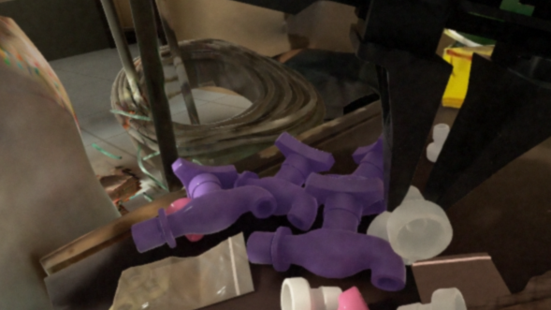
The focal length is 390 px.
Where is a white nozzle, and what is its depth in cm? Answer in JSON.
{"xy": [416, 226], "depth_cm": 16.7}
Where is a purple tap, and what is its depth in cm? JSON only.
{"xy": [340, 197], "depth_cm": 23.6}
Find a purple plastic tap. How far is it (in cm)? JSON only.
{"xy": [218, 210], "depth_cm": 25.6}
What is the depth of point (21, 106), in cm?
29.0
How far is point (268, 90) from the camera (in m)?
0.662
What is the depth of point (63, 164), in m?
0.316
